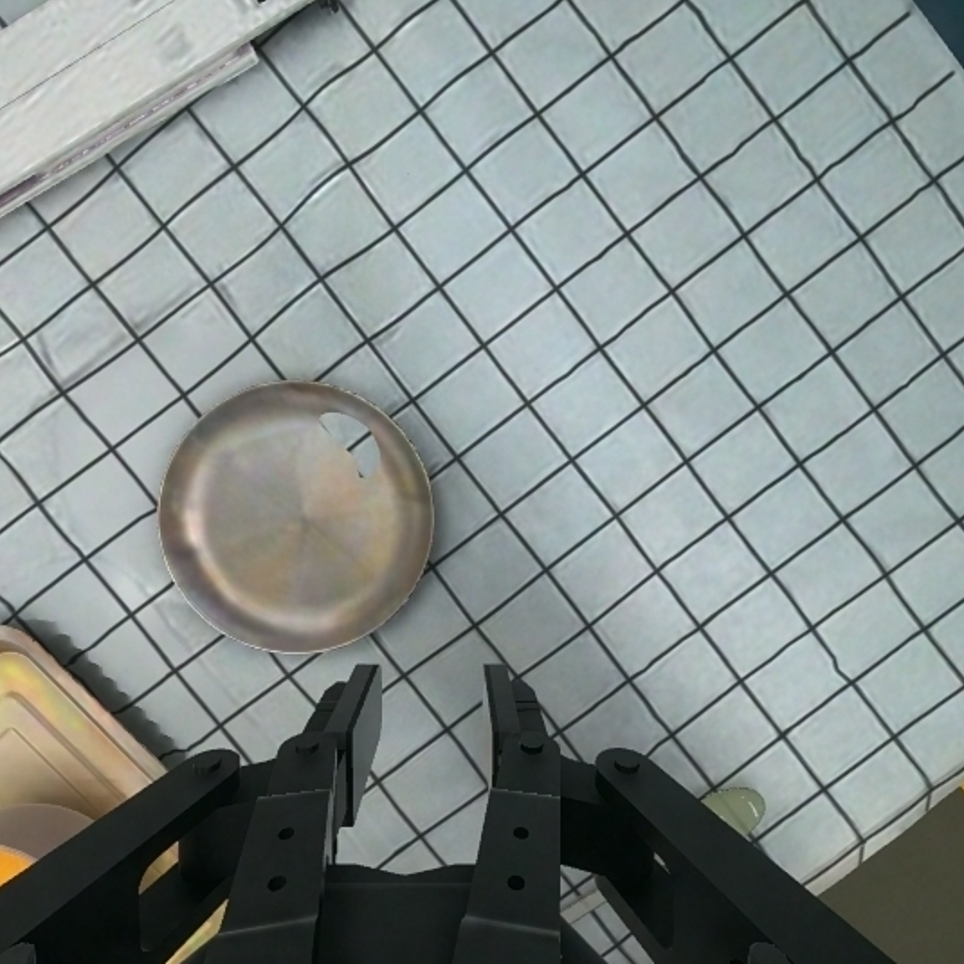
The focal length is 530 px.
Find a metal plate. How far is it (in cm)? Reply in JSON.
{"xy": [271, 572], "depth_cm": 27.5}
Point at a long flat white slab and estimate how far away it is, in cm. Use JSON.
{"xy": [74, 83], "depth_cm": 24.9}
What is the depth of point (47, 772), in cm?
27.8
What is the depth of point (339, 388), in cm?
26.3
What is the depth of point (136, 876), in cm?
8.5
